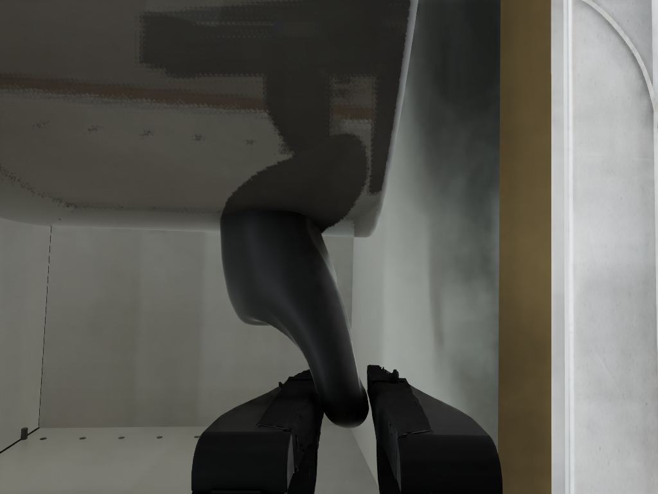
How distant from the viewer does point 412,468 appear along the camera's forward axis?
8.0cm

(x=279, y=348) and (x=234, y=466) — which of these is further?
(x=279, y=348)

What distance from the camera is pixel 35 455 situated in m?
0.36

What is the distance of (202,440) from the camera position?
86 millimetres

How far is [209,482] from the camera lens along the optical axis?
0.08 meters

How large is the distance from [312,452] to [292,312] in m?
0.04

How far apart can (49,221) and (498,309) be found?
15.2 centimetres

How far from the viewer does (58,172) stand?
0.11m

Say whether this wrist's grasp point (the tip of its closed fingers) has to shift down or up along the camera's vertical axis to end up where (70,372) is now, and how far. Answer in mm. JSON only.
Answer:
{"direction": "down", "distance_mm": 70}

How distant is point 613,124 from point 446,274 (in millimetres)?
441

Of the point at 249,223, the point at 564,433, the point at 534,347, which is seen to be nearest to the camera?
the point at 249,223

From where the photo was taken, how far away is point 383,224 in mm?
332

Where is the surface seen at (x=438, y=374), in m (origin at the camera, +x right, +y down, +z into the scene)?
(0.050, 0.059, 0.211)

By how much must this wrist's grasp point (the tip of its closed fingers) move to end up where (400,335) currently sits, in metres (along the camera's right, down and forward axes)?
(0.037, 0.007, 0.111)

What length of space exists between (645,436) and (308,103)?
59.2 cm

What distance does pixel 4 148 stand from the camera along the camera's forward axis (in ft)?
0.34

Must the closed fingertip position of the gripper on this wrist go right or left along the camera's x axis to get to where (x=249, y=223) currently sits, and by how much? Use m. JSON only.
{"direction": "left", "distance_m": 0.028}

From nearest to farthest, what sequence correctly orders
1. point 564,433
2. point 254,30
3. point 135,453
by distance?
point 254,30 → point 135,453 → point 564,433

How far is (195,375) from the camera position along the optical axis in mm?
436

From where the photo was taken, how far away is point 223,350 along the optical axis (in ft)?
1.44

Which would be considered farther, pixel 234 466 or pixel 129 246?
pixel 129 246

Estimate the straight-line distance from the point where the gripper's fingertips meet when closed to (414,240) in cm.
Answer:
11.0

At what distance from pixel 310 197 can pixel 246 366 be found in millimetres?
357

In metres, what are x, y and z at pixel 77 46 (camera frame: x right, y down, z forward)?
(-0.043, -0.034, 0.079)

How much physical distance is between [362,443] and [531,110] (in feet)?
1.00

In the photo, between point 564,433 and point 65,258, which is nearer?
point 65,258

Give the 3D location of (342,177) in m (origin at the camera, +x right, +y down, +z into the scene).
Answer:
(0.003, -0.016, 0.107)
